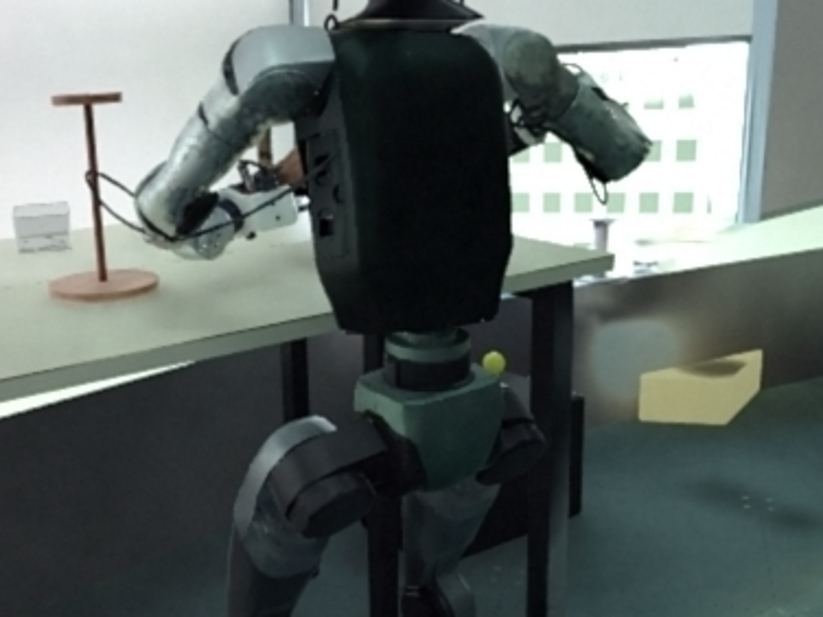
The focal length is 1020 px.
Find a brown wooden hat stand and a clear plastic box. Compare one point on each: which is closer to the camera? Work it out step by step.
Brown wooden hat stand: pixel (86, 294), depth ~ 127.3 cm
Clear plastic box: pixel (38, 237), depth ~ 162.8 cm
Depths: 127.3 < 162.8
Answer: brown wooden hat stand
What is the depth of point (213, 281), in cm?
137.2
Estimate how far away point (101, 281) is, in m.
1.336
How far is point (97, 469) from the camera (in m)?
2.115
